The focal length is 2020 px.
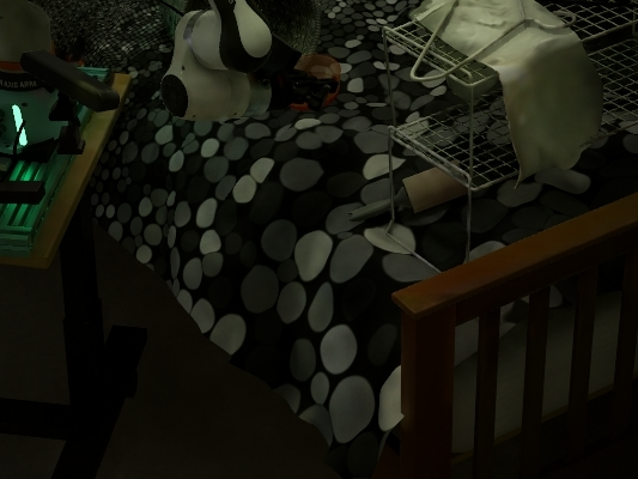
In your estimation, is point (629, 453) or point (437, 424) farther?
point (629, 453)

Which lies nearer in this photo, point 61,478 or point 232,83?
point 232,83

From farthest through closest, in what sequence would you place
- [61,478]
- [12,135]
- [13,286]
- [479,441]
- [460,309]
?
[13,286]
[61,478]
[12,135]
[479,441]
[460,309]

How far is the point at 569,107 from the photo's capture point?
329.0 centimetres

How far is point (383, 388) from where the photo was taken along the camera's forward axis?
3245 mm

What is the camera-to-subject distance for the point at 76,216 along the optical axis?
143.65 inches

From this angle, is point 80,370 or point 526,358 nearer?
point 526,358

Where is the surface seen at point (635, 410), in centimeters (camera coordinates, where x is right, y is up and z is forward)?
(66.5, -35.9, 425.7)

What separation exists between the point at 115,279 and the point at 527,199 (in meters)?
1.438

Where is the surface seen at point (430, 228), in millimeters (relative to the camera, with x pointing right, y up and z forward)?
(190, 19, 3448)

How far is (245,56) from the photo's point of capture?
318.5 cm

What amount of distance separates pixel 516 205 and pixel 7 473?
4.212 feet

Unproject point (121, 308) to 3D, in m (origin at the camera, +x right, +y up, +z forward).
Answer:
(-0.445, -0.155, 4.566)

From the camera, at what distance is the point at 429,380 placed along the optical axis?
313.0cm

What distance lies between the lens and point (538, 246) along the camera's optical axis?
10.381ft

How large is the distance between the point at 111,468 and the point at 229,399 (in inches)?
12.45

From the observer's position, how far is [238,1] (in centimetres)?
317.7

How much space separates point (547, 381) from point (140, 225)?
2.845ft

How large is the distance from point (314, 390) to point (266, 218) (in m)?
0.344

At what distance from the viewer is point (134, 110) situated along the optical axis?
389.2 cm

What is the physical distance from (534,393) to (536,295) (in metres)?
0.206

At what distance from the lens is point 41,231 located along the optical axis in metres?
3.436

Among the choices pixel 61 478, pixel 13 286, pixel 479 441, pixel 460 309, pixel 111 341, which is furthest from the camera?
pixel 13 286
